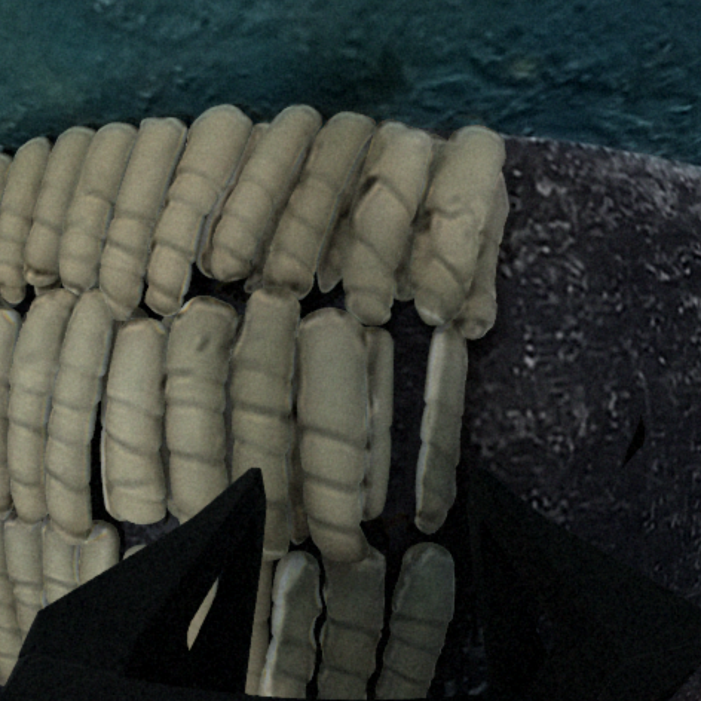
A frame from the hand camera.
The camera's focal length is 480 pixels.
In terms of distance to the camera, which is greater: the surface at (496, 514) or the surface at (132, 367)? the surface at (132, 367)
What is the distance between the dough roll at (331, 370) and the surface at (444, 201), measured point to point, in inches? 3.1 inches
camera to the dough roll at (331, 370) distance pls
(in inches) 6.3 inches
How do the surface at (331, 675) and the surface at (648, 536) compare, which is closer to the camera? the surface at (331, 675)
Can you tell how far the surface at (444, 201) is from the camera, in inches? 6.9 inches
